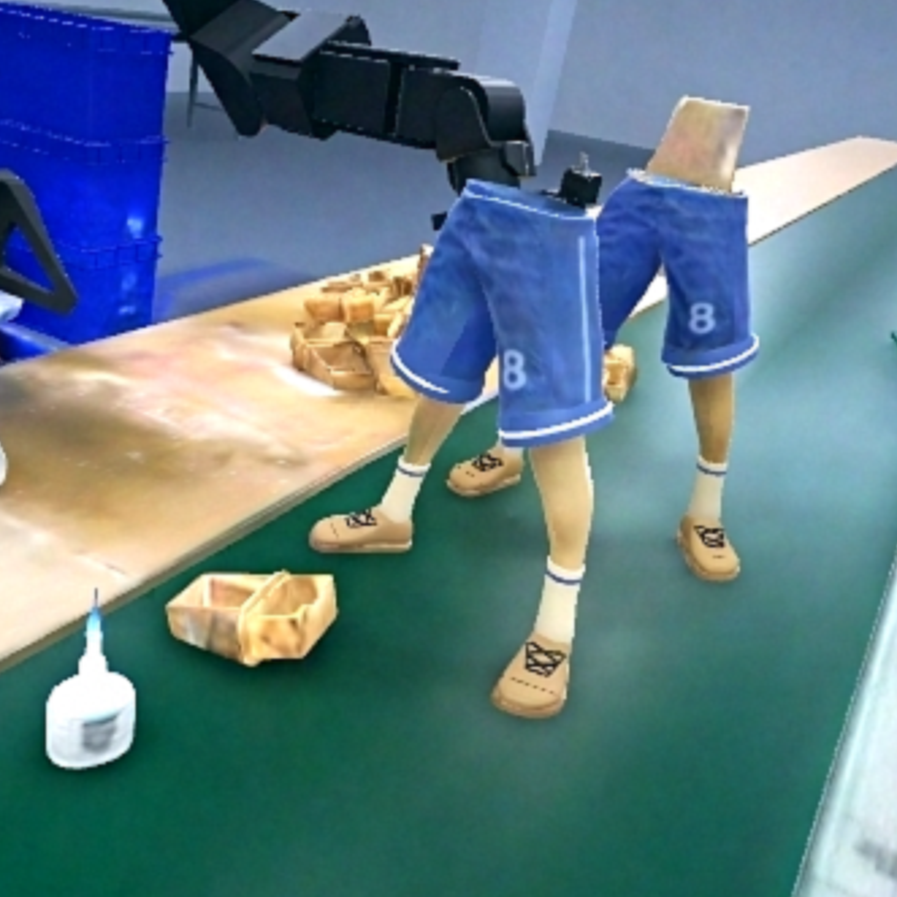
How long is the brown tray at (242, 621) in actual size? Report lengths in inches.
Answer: 4 inches
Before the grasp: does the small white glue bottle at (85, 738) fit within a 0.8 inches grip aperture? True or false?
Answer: false
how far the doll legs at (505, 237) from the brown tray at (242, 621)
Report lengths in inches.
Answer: 10 inches
